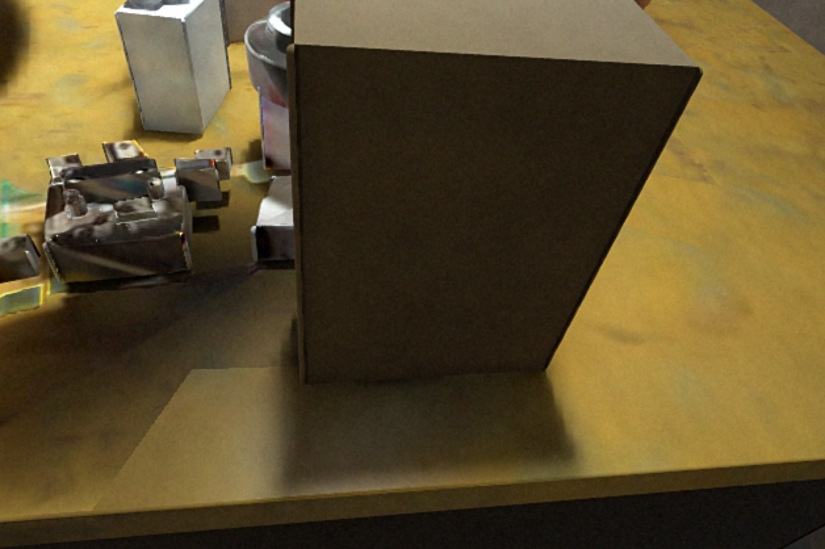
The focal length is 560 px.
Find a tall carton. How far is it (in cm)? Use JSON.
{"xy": [470, 97], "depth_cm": 14.6}
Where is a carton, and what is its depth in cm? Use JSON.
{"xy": [184, 80], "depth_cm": 31.9}
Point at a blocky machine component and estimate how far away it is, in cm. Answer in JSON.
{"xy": [103, 204], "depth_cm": 25.8}
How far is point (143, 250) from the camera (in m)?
0.251
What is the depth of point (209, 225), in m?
0.293
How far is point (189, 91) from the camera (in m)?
0.324
